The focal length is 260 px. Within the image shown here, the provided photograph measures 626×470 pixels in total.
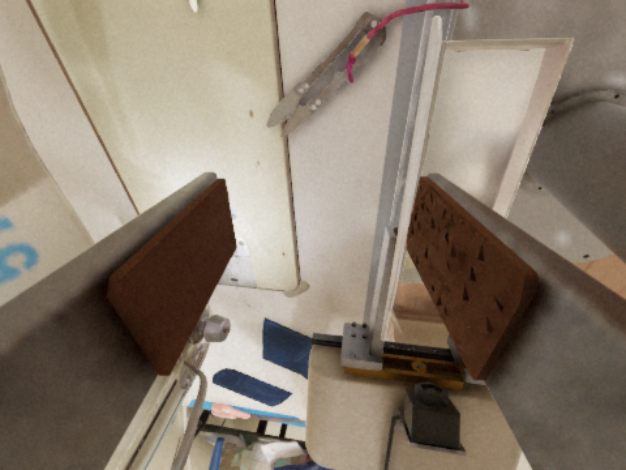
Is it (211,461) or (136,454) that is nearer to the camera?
(136,454)

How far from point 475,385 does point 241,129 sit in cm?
25.3

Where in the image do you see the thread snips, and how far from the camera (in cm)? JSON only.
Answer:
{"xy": [357, 55], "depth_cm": 17.2}

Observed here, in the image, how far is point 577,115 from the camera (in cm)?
42.8

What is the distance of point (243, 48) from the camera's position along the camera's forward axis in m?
0.187

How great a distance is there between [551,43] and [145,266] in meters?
0.140

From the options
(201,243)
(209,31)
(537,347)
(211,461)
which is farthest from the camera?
(211,461)

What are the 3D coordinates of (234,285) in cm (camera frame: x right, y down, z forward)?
(-10.3, 6.6, 35.1)

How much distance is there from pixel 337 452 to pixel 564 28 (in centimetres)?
64.1

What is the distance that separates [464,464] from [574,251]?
0.710 m

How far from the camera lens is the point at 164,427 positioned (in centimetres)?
18.1

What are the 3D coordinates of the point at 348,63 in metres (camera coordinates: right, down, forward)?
(0.024, -0.112, 0.173)

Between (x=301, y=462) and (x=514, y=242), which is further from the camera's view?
(x=301, y=462)

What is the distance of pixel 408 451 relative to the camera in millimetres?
179

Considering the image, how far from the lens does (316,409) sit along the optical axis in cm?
18.6

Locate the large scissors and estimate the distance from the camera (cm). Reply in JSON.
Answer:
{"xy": [234, 413], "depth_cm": 63.6}

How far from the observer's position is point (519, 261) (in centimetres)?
4.0

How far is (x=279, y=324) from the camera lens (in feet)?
1.278

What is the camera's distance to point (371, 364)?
6.64 inches

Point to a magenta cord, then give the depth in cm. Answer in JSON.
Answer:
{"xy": [401, 13], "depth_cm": 15.6}
